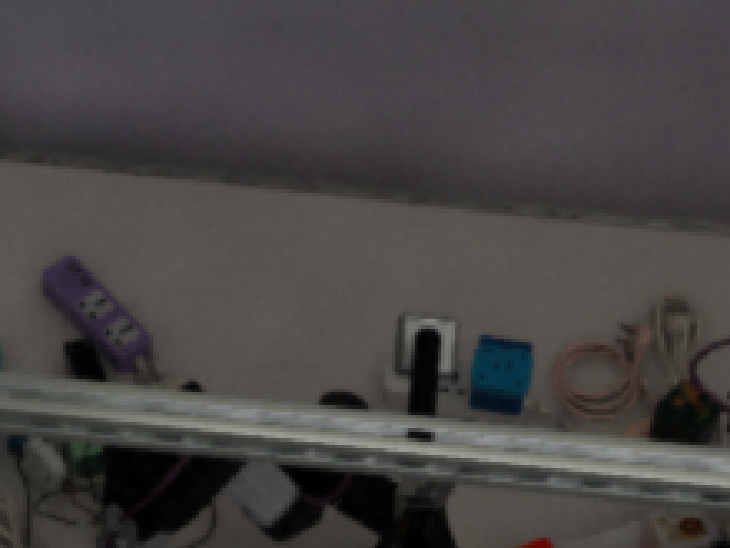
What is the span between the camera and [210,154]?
119.57 inches

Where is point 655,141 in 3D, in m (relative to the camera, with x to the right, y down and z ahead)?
(0.344, -0.158, 2.944)

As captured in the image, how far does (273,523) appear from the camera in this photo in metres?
2.462

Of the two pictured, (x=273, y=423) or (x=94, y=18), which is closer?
(x=273, y=423)

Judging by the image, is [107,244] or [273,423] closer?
[273,423]

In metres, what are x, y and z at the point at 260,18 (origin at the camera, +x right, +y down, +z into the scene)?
(-0.121, -0.295, 2.841)

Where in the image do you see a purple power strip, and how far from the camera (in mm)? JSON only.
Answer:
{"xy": [121, 340], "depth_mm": 2801}

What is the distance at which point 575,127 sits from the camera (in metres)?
2.938

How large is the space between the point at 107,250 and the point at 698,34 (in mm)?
733

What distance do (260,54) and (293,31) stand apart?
0.192ft

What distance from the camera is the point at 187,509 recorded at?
227.0 cm

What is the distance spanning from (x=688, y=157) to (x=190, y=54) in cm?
60.5

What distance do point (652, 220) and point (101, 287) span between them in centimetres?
68.6

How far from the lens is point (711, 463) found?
157.3 centimetres

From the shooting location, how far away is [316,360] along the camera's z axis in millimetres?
2840

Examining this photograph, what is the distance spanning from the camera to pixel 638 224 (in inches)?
119.61

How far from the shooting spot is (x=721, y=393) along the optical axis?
2.846 meters
